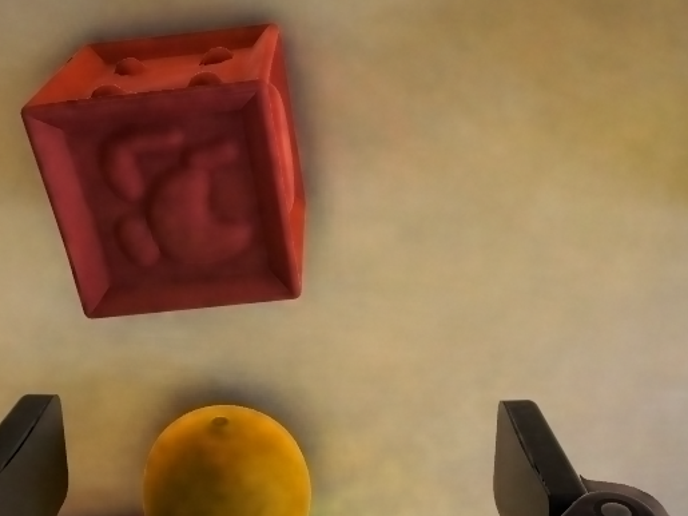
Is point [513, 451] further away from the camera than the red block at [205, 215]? No.
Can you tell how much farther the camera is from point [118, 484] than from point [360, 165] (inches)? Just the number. 2.4
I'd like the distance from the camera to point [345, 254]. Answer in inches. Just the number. 10.2
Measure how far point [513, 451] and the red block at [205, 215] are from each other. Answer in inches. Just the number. 3.5
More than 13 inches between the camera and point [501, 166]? No.
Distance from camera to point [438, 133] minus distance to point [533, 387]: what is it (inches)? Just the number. -1.8
